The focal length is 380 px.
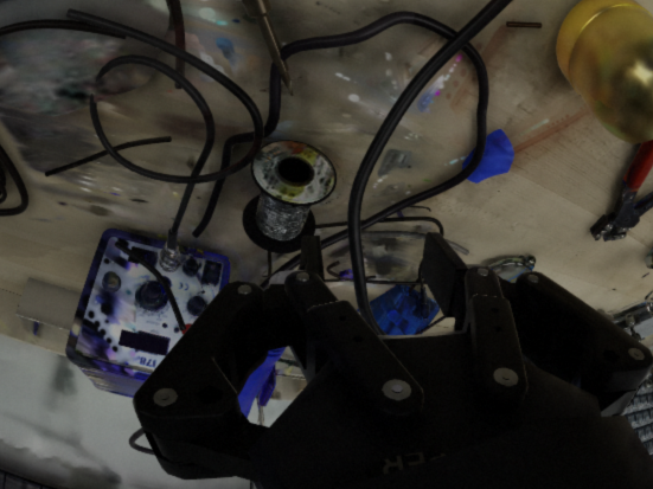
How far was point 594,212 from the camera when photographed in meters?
0.290

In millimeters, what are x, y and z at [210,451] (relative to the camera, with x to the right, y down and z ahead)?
(-24, 45, 71)

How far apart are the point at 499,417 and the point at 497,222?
0.265 meters

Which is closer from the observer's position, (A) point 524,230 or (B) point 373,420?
(B) point 373,420

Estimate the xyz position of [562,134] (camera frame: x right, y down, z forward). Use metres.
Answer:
(0.162, -0.074, 0.220)

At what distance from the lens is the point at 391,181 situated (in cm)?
26.9

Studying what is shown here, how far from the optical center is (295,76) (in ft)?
0.646

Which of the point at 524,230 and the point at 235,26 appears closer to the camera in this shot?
the point at 235,26

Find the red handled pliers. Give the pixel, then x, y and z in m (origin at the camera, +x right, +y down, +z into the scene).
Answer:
[646, 154], at (0.239, -0.064, 0.209)

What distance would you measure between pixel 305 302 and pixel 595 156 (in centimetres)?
25.7

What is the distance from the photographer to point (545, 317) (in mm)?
121

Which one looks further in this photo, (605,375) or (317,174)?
(317,174)

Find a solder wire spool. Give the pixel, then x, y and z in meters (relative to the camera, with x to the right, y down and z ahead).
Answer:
(285,218), at (-0.026, -0.016, 0.236)

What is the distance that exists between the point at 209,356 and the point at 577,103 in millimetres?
249

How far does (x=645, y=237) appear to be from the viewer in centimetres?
32.0

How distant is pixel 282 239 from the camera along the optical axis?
25.6 centimetres

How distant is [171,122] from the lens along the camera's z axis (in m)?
0.222

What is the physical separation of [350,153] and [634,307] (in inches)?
22.75

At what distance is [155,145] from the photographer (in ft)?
0.782
